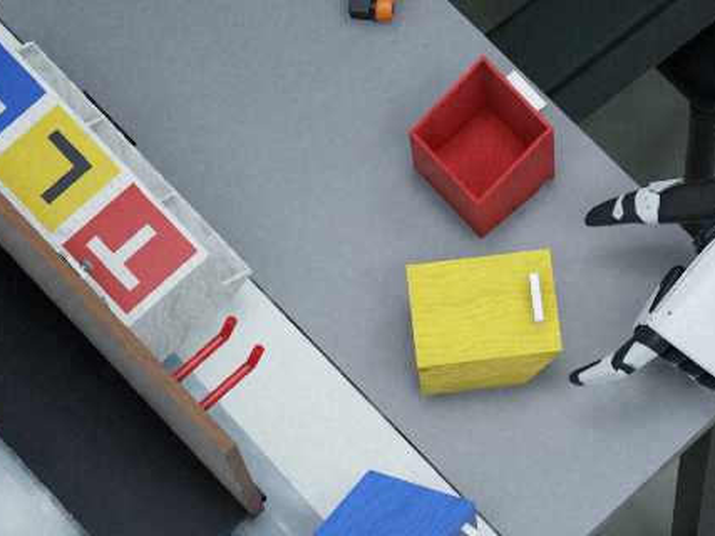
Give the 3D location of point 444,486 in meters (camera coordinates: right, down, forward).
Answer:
(0.059, 0.149, 2.125)

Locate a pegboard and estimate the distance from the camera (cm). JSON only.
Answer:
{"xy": [82, 431], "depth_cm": 214.0}

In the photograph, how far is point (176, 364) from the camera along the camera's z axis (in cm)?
216.5

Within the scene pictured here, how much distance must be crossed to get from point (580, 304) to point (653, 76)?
2.874ft

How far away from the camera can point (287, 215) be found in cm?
219.4

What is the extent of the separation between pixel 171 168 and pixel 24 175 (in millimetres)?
172

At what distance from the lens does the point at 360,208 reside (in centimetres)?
219.1

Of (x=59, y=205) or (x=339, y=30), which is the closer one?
(x=59, y=205)

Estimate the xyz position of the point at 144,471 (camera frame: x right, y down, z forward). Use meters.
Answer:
(-0.145, 0.139, 2.127)

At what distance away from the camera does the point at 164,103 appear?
222.7cm

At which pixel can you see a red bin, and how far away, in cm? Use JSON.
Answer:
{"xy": [506, 163], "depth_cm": 218.7}

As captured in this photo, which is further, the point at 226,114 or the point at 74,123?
the point at 226,114

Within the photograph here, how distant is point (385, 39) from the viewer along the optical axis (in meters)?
2.230

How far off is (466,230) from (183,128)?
0.217 metres

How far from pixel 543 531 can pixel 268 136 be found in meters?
0.347

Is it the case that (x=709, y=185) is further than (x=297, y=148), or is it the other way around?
(x=297, y=148)

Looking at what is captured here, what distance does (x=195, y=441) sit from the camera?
205.7cm

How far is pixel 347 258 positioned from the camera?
85.84 inches

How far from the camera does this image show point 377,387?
2150 mm

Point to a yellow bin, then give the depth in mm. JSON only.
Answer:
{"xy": [464, 330], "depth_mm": 2085}
